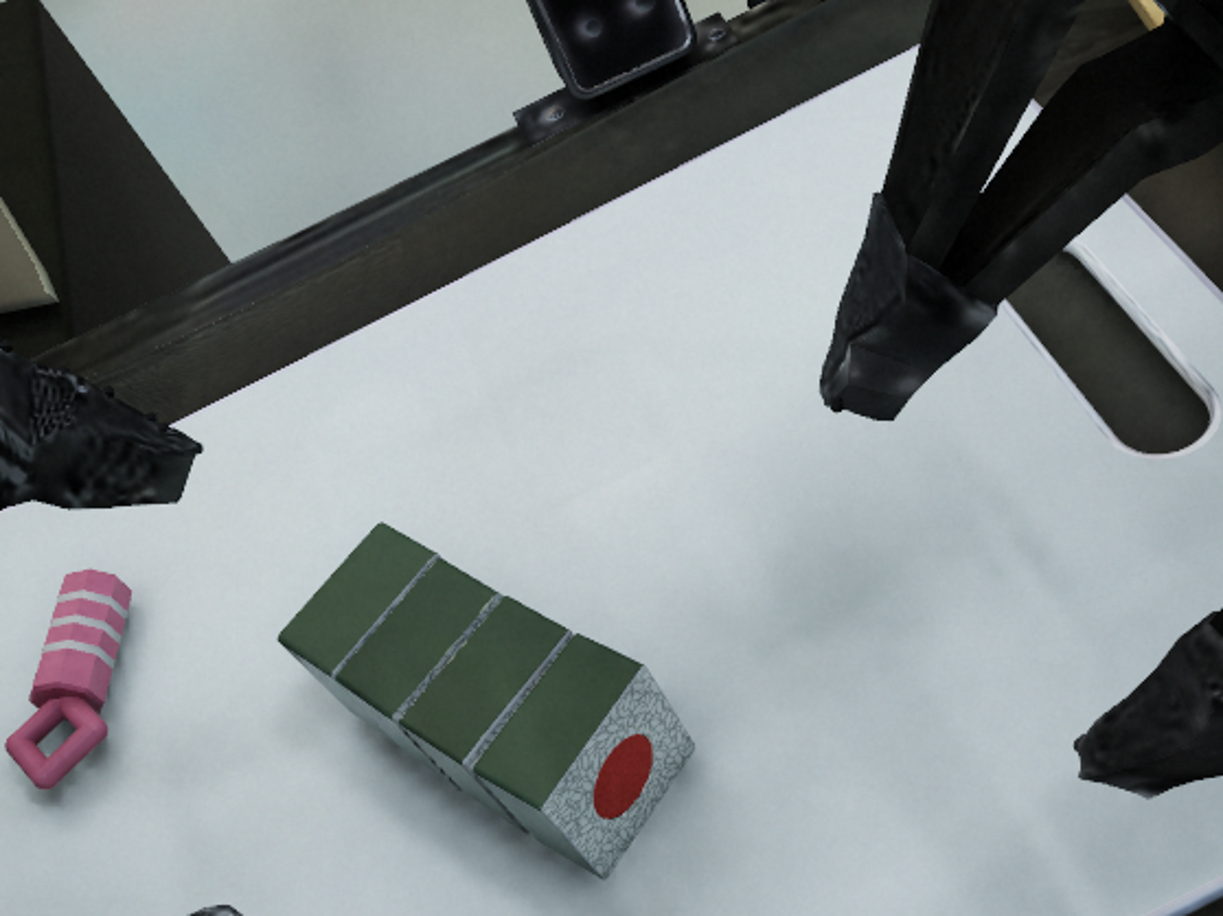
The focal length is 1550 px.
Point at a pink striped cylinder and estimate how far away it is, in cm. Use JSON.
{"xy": [88, 665], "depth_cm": 40.7}
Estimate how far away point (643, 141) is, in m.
0.50
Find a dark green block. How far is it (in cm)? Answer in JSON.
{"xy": [378, 669], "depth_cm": 34.6}
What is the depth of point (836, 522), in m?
0.38
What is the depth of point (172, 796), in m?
0.39
